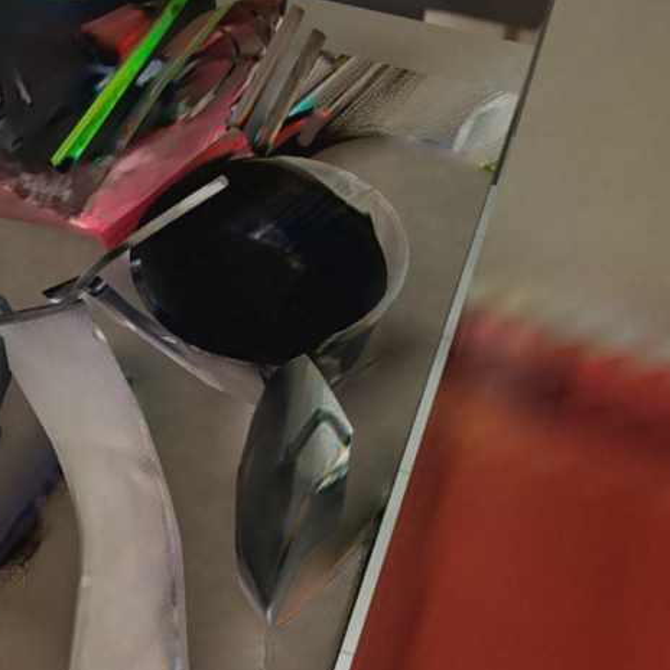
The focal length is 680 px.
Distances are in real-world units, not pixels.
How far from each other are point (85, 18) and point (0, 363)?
0.54 metres

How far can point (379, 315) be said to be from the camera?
1.934 ft

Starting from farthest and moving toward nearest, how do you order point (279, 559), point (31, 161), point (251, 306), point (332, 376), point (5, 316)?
1. point (31, 161)
2. point (251, 306)
3. point (332, 376)
4. point (5, 316)
5. point (279, 559)

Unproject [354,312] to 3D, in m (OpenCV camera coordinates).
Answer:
(0.021, -0.024, 0.733)

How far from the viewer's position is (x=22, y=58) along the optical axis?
2.672 feet

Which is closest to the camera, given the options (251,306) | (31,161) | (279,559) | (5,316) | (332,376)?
(279,559)

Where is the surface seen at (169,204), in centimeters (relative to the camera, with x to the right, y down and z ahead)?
(-16.3, -12.9, 67.4)

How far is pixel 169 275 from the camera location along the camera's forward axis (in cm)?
69.1

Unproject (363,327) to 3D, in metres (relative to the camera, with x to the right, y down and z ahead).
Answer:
(0.024, -0.007, 0.581)

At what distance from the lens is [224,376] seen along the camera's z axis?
1.996 feet

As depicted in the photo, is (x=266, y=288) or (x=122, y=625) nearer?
(x=122, y=625)

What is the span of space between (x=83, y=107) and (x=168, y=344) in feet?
1.26

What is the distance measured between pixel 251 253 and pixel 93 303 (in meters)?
0.23

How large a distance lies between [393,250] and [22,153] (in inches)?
18.40

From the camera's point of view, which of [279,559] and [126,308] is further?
[126,308]

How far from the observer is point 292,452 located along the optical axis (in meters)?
0.50

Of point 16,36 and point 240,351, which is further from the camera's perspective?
point 16,36

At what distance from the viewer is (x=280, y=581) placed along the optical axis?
0.49 m

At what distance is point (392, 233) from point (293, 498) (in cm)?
29.2

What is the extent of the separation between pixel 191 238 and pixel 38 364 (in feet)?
0.73

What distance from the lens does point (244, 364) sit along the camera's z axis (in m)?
0.58

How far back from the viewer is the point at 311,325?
72.2cm

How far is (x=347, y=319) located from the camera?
0.73 meters
